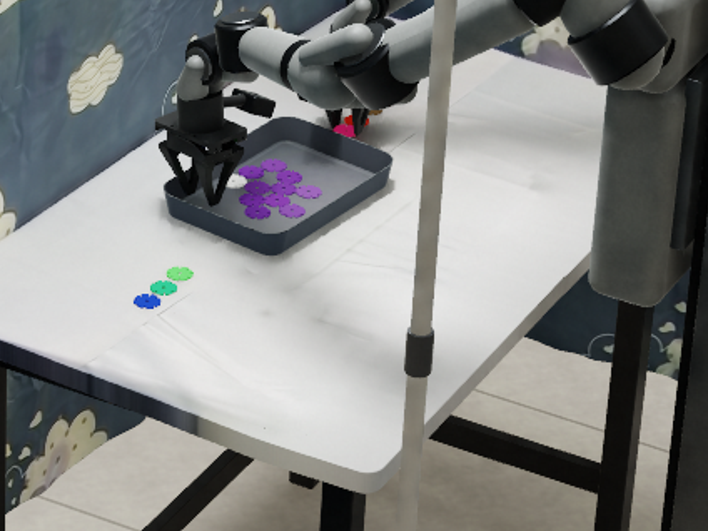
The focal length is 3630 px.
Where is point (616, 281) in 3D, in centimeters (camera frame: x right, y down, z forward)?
(30.4, 1.8, 419.9)

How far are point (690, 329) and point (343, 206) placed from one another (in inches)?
19.34

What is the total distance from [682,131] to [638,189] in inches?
3.43

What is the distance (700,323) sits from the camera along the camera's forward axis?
4.212m

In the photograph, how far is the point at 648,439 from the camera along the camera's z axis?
5456 mm

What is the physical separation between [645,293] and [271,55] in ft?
1.677

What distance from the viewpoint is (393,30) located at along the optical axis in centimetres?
402.4

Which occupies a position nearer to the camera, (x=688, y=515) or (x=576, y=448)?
(x=688, y=515)

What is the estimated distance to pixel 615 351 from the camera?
4.926 metres

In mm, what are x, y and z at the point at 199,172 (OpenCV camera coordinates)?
(-187, -112, 4392)

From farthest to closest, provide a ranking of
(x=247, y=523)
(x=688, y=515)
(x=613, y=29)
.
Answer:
(x=247, y=523) → (x=688, y=515) → (x=613, y=29)

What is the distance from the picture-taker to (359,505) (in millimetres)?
4114

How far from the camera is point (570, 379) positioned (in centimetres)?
559.1

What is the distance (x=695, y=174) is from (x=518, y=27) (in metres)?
0.313

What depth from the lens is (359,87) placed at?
403.7 centimetres

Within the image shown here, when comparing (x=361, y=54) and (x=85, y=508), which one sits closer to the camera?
(x=361, y=54)

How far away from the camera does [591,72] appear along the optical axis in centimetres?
396.4

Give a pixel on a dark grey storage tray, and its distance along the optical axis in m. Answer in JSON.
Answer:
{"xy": [343, 167], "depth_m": 4.581}
